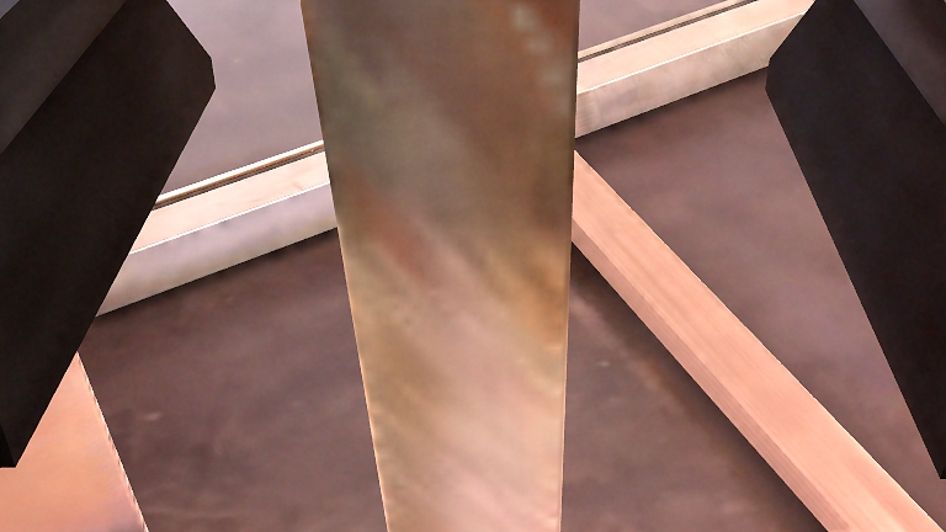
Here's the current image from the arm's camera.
Project the fingertip-to-spot at column 116, row 480 vector onto the approach axis: how long is it? Use a full sentence.
Projected onto the approach axis, the distance from the fingertips to the spot at column 116, row 480 comes to 3.1 in.
Estimate how far the spot at column 116, row 480 sits to the left or right of the gripper tips. Use a full sentence.
The arm's lateral step to align the jaws with the spot at column 116, row 480 is 3.2 in to the left.
Is the gap between the fingertips and the spot at column 68, row 487 smaller than 4 in?
no
